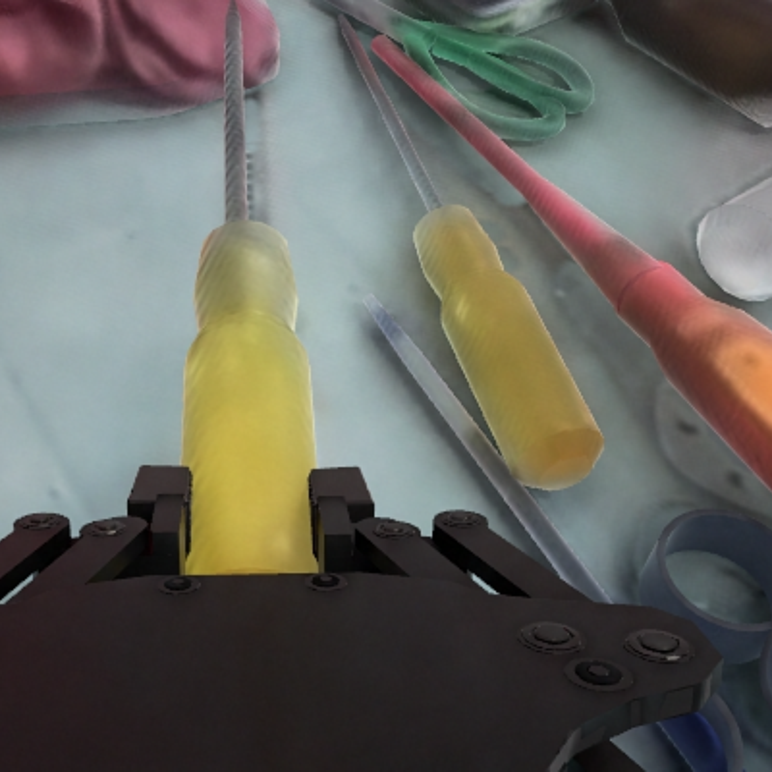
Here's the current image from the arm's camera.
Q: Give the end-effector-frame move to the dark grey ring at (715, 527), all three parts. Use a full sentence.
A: Your fingertips get to the dark grey ring at (715, 527) if you move the hand 10.2 cm to the right, 2.7 cm down and 5.5 cm forward.
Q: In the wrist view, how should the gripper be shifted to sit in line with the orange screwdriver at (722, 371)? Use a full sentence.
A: Aligning the claw with the orange screwdriver at (722, 371) in the gripper frame takes 10.5 cm to the right and 0.5 cm up.
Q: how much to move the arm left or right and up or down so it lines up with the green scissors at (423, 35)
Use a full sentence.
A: Lining the jaws up with the green scissors at (423, 35) requires a translation of 6.0 cm to the right and 8.3 cm up.
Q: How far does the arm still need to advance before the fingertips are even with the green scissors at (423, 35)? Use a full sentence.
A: Measured along the approach axis, the fingertips are short of the green scissors at (423, 35) by 22.0 cm.
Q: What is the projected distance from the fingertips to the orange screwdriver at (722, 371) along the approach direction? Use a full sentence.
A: Depth-wise, along the approach, the orange screwdriver at (722, 371) lies in front of the fingers by 6.7 cm.
